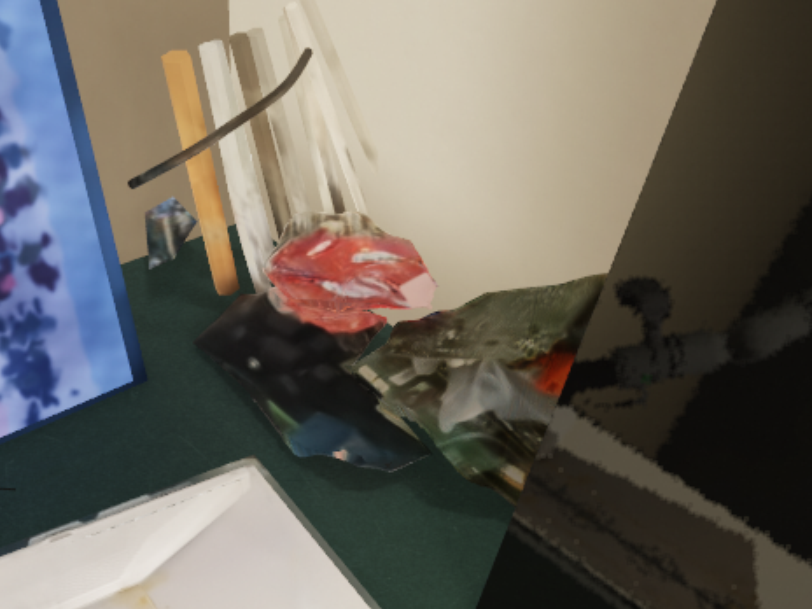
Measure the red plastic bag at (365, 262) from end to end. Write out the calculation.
Real size ≈ 14.7 cm
Opposite edges: (266, 262), (423, 262)
Size in the image = 423 − 266 = 157 px
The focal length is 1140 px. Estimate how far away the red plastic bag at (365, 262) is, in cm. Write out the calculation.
Distance = focal length × real size / size in the image = 1140 × 14.7 / 157 = 106.7 cm
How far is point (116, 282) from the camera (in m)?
1.030
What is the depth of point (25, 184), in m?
0.941
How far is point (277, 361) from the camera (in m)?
1.064
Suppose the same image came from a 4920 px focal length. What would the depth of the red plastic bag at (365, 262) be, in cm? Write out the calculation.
Distance = focal length × real size / size in the image = 4920 × 14.7 / 157 = 460.7 cm
